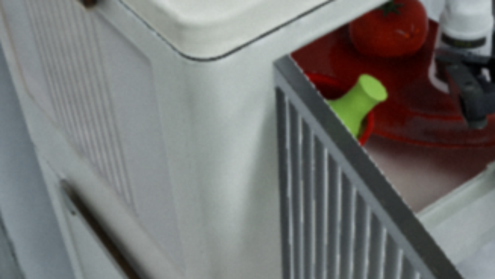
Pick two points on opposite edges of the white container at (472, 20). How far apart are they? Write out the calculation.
Real size ≈ 3.7 cm
Edge pixels: (439, 15), (493, 24)
Apparent size = √((493 - 439)² + (24 - 15)²) = 55 px
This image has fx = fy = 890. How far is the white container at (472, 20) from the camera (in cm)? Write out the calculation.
Distance from the camera = focal length · real size / apparent size = 890 · 3.7 / 55 = 59.9 cm
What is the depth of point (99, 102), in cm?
50.9
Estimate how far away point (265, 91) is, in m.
0.387
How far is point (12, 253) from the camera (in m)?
0.823
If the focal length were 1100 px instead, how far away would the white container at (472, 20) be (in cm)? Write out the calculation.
Distance from the camera = focal length · real size / apparent size = 1100 · 3.7 / 55 = 74.0 cm
